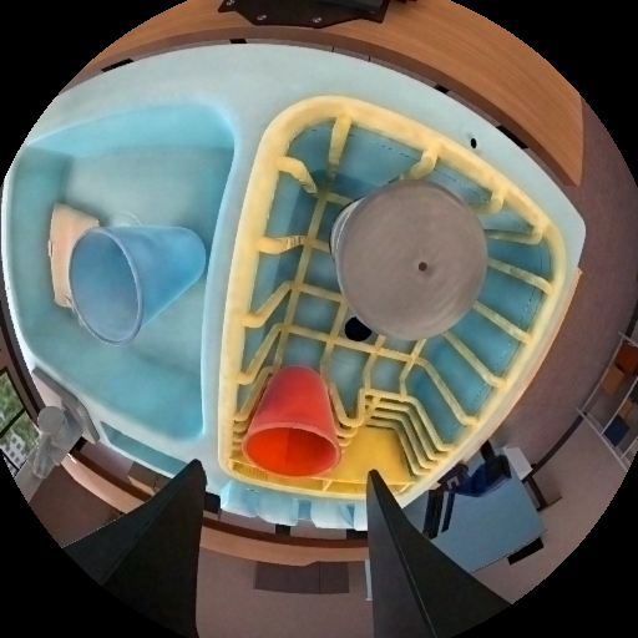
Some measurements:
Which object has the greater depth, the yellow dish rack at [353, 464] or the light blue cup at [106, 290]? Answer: yellow dish rack
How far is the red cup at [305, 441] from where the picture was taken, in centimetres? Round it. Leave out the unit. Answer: 11
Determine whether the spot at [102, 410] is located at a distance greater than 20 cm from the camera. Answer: No
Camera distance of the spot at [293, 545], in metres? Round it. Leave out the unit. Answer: 0.22
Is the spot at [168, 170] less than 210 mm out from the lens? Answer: Yes
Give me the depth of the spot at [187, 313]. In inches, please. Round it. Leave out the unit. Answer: 6
